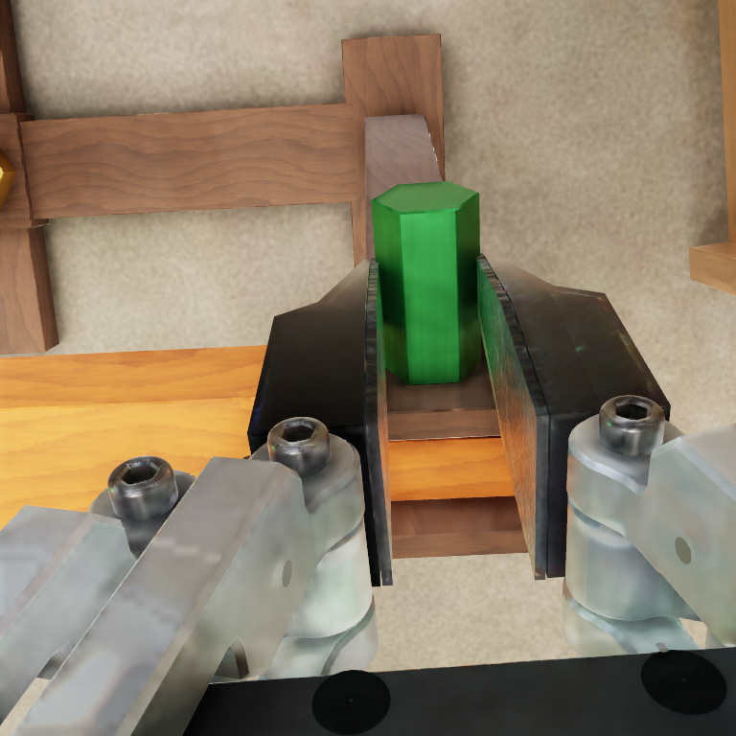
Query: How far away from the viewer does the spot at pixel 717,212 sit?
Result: 339 mm
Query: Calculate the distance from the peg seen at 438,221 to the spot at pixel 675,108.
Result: 250 mm
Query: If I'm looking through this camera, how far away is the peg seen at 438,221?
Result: 120 mm
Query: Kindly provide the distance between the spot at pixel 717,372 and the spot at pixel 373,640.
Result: 310 mm
